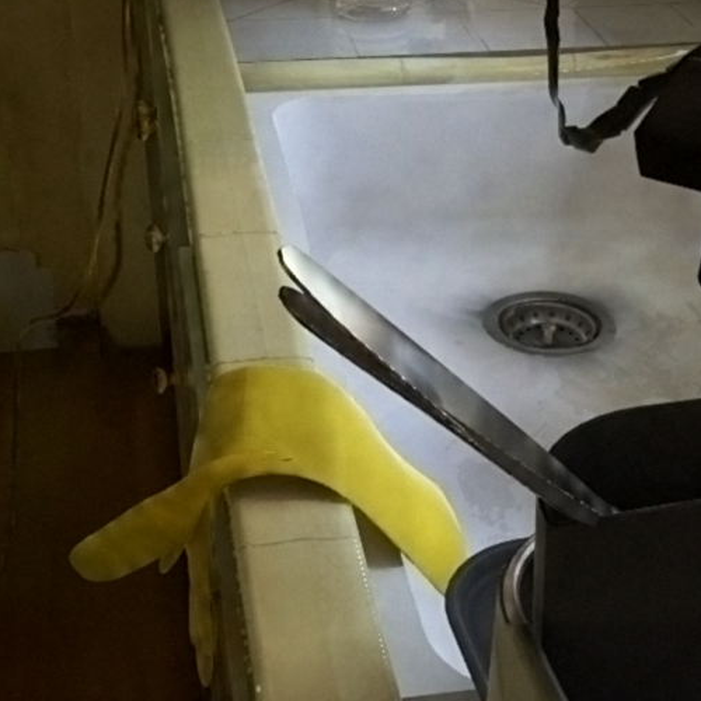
Behind pixel x=541, y=272, at a greater camera distance, sits pixel x=126, y=599, by 0.72 m.
Between pixel x=45, y=429 and the table knife at x=571, y=497, the one that lies farther from the camera is pixel x=45, y=429.
By my estimate, the yellow glove at x=323, y=439 is 0.65 m from the camera.
Measured in 3D, the distance from pixel x=339, y=683 to the yellow glove at x=323, y=439 is 0.15 m.
The camera sees pixel x=651, y=11 at a depth of 1.29 m.
